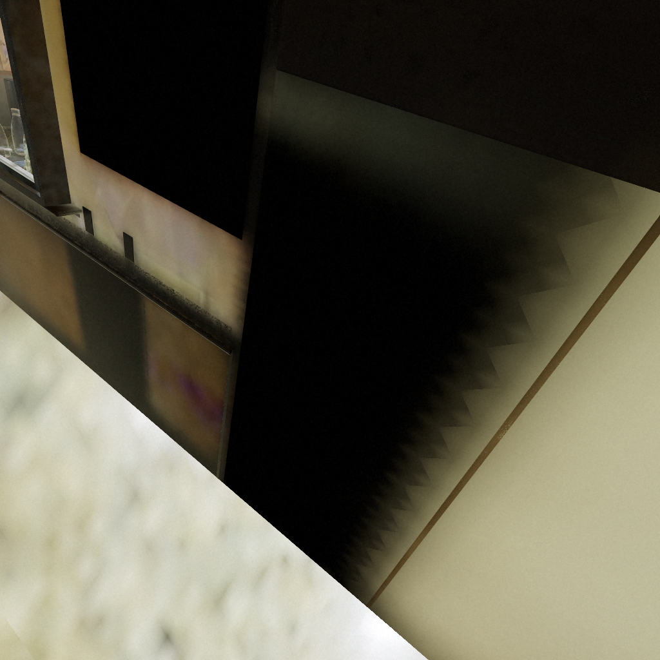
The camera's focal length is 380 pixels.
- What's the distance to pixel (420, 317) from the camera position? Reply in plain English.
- It's roughly 100.7cm from the lens.
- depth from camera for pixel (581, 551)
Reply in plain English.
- About 101.3cm from the camera.
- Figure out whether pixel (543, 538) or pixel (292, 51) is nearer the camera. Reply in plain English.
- Pixel (292, 51) is closest.
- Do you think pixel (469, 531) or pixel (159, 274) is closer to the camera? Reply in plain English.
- Going with pixel (469, 531).
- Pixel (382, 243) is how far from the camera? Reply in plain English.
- I'd say 98.5cm.
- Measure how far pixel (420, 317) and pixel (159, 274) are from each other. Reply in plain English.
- Estimated: 114.7cm.
